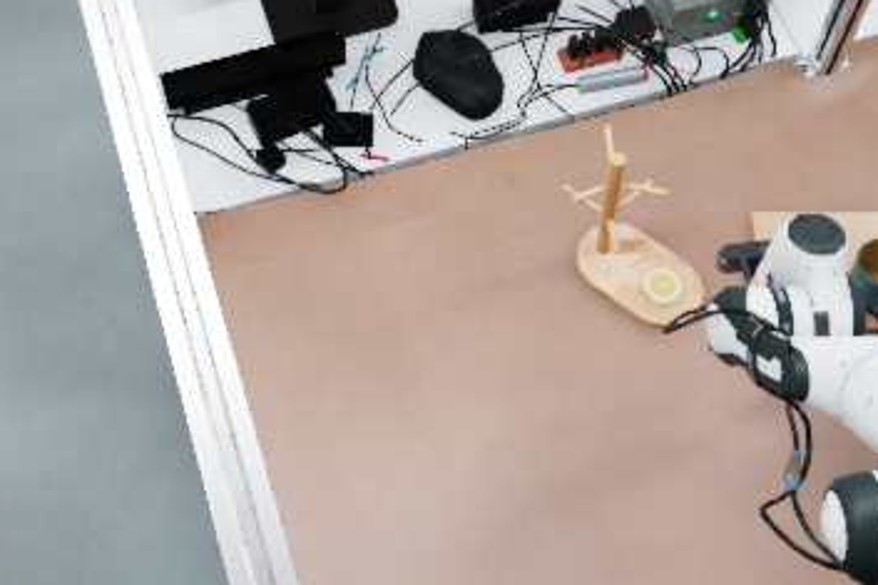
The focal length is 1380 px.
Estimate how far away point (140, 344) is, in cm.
307.9
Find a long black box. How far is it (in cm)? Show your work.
Location: (232, 83)
Edges: (164, 92), (345, 44)
Apparent size = √((345 - 164)² + (92 - 44)²) = 187 px
True size ≈ 32.9 cm
Distance from the camera = focal length × true size / apparent size = 1380 × 32.9 / 187 = 242.8 cm
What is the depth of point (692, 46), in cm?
244.2
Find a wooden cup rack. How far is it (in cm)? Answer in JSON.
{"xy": [625, 267], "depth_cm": 224.1}
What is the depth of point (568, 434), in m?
2.127
